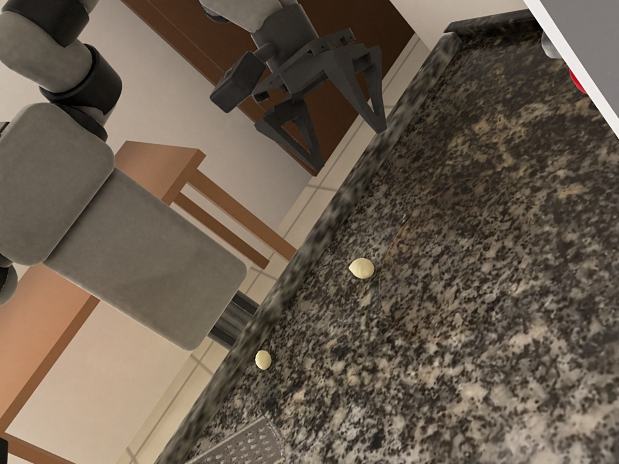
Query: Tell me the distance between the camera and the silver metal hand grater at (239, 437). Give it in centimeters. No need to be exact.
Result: Approx. 59 cm.
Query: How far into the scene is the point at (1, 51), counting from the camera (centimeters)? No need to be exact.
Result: Approx. 77 cm.
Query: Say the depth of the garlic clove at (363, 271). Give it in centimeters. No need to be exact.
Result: Approx. 73 cm.
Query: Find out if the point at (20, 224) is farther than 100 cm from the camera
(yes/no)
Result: No.
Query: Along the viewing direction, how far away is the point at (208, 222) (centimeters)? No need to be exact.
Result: Approx. 253 cm.
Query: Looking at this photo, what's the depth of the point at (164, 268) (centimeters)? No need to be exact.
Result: Approx. 95 cm.
